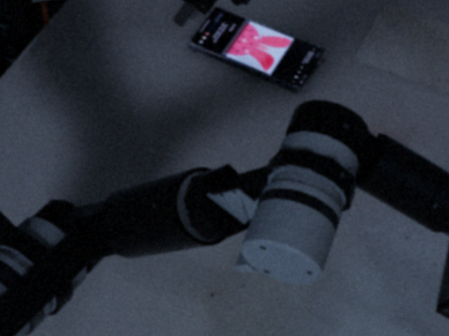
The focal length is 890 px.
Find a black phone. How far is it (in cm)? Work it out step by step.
Location: (256, 58)
Edge pixels: (200, 25), (314, 73)
Span in pixels = √((314 − 200)² + (73 − 25)²) = 124 px
Physical span ≈ 16.8 cm
Depth = focal length × physical span ÷ span in pixels = 890 × 16.8 ÷ 124 = 120.6 cm
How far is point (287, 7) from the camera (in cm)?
122.6
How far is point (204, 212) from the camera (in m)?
0.66
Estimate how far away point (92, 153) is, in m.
1.09
